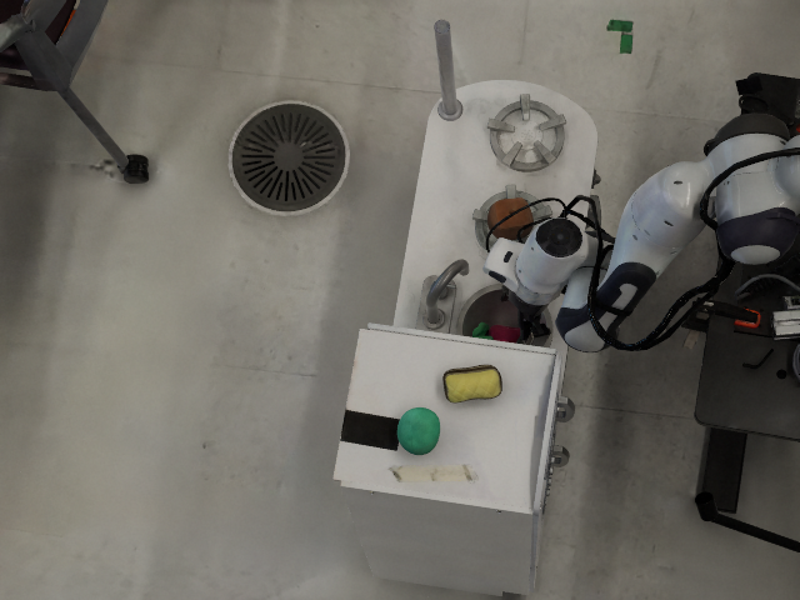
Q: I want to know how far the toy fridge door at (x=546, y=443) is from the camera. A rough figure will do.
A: about 3.1 m
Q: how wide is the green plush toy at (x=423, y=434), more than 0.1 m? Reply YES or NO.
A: NO
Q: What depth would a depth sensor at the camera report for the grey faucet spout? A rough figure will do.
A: about 3.5 m
